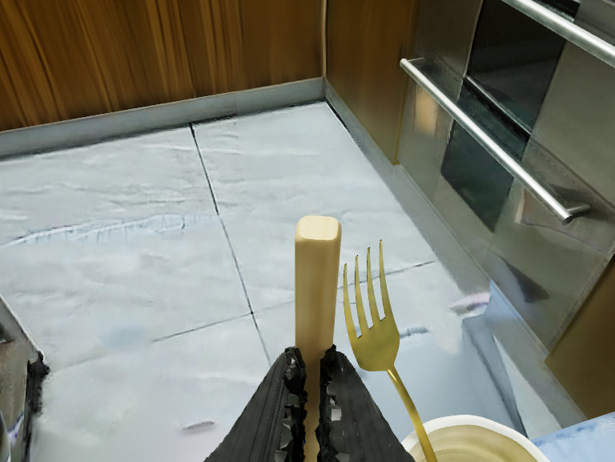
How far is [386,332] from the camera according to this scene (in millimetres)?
223

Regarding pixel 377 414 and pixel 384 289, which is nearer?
pixel 377 414

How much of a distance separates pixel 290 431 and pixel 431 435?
0.195 meters

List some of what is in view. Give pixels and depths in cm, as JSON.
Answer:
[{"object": "gold fork", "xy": [383, 332], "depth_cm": 22.3}]

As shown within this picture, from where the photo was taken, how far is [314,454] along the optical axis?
0.111m

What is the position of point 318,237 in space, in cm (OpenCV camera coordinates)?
(0.2, 0.1, 7.2)

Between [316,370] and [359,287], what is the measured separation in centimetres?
11.3

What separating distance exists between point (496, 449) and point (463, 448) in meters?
0.019

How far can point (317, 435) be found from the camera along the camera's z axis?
94 millimetres

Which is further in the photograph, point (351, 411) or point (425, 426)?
point (425, 426)

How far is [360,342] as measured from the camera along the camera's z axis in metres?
0.215

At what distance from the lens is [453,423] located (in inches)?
9.30

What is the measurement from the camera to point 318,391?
3.72 inches

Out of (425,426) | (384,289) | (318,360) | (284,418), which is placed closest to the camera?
(284,418)

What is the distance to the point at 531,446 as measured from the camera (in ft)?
0.748

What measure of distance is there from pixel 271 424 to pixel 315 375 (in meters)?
0.027

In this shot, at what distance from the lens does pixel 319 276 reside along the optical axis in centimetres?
7.5

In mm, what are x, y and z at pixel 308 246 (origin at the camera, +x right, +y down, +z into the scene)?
(0, 2, 71)
